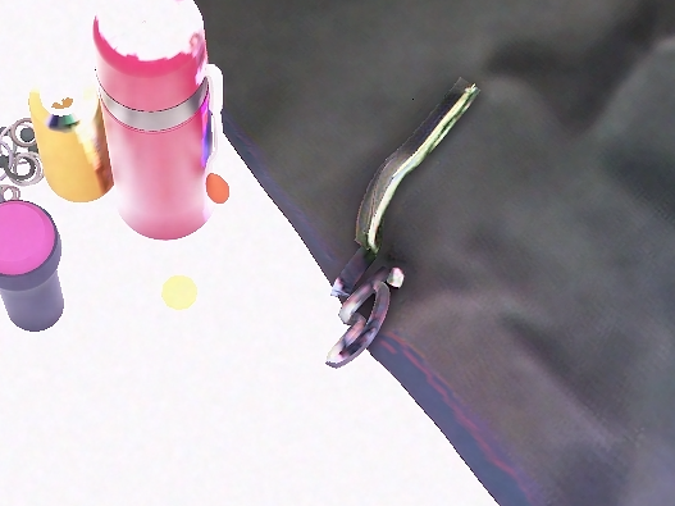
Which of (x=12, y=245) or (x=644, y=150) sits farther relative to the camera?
(x=644, y=150)

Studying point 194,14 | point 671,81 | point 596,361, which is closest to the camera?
point 194,14

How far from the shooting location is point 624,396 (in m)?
1.298

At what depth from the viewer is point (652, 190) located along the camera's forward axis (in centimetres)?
135.9

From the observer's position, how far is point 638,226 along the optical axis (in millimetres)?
1347

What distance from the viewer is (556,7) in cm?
142.0

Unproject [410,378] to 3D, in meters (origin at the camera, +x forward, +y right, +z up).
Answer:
(1.302, 0.047, -0.081)

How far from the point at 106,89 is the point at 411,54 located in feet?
0.979

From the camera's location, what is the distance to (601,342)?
1.314 meters

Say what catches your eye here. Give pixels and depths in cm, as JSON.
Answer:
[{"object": "pink flask", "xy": [140, 144], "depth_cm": 121.6}, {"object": "dark container", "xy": [27, 274], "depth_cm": 121.6}, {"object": "small yellow disc", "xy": [178, 299], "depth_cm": 131.6}, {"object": "long dark strip", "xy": [342, 355], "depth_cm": 130.2}]

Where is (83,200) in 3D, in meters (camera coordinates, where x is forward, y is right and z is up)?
(1.349, -0.170, 0.035)

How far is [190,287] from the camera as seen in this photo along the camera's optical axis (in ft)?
4.330

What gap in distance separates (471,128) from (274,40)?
0.152 m

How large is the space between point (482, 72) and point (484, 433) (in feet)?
0.876

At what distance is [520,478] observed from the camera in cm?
127.3

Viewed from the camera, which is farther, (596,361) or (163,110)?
(596,361)

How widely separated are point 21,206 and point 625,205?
408mm

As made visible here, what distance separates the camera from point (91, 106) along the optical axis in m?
1.262
